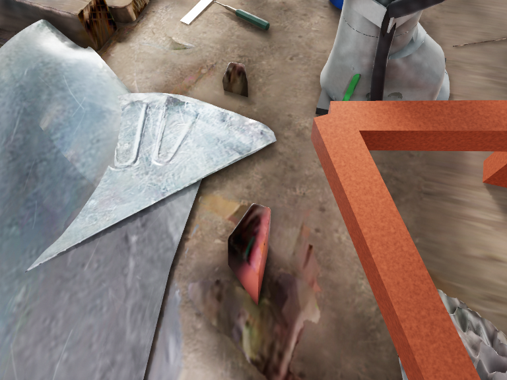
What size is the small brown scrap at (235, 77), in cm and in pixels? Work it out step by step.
Physical size ≈ 5.9 cm
Edges: (235, 62), (235, 93)
Size in pixels = 93 - 62 = 31 px
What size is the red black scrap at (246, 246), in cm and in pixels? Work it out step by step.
Physical size ≈ 11.8 cm
Edges: (240, 283), (255, 203)
Size in pixels = √((255 - 240)² + (283 - 203)²) = 81 px
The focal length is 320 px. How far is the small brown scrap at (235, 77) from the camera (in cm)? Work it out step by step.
Distance from the camera = focal length × physical size / size in pixels = 320 × 5.9 / 31 = 60.9 cm
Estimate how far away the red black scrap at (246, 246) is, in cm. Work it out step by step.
Distance from the camera = focal length × physical size / size in pixels = 320 × 11.8 / 81 = 46.6 cm
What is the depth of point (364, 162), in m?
0.366
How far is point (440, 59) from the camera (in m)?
0.511
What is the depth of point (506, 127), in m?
0.373
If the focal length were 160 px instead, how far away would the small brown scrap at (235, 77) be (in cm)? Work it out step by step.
Distance from the camera = focal length × physical size / size in pixels = 160 × 5.9 / 31 = 30.5 cm
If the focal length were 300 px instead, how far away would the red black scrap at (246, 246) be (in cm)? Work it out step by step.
Distance from the camera = focal length × physical size / size in pixels = 300 × 11.8 / 81 = 43.7 cm
